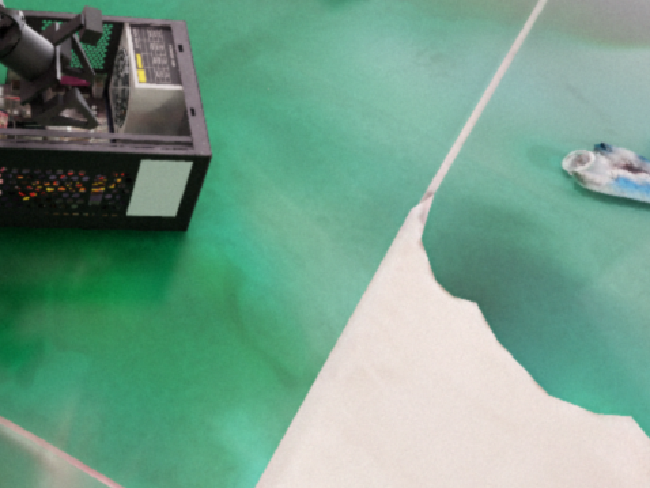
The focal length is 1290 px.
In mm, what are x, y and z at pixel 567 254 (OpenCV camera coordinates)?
(386, 18, 2113)

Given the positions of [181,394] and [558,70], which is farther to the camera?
[558,70]

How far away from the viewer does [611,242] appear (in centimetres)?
216.1

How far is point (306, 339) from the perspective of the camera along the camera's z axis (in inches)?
72.84

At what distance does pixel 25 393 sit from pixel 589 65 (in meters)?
1.288

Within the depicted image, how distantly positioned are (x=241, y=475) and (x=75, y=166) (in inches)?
18.55

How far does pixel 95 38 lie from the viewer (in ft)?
5.122

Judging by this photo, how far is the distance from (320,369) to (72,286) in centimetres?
36.8

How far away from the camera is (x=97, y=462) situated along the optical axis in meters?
1.625

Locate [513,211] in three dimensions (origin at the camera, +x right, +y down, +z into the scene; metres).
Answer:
(0.304, -0.053, 2.140)

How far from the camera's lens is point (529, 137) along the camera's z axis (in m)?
2.266

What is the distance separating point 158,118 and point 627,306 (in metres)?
0.796

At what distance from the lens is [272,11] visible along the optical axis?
227.9 centimetres

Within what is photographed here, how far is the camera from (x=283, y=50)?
2.223 meters

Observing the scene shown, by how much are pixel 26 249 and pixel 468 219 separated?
0.717 m

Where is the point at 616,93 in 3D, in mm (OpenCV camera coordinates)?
(527, -274, 2413)

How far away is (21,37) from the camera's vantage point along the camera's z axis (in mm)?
1548

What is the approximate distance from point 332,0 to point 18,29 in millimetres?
914

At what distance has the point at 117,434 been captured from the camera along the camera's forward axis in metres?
1.660
